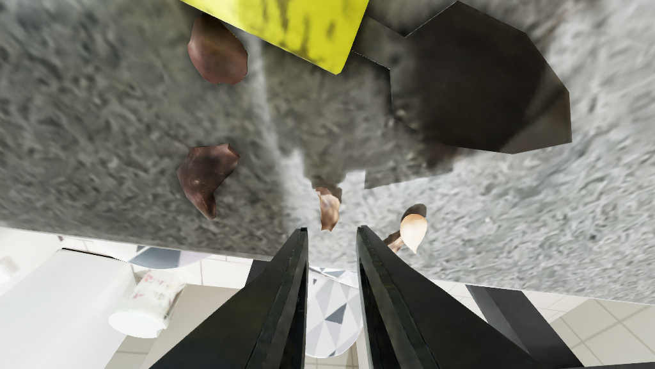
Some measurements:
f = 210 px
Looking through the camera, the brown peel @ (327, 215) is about 12.2 centimetres away.
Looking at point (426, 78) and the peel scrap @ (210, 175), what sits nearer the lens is point (426, 78).
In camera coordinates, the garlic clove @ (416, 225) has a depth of 11.8 centimetres.
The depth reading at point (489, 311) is 37.6 centimetres.
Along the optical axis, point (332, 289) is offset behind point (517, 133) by 60.3 centimetres.
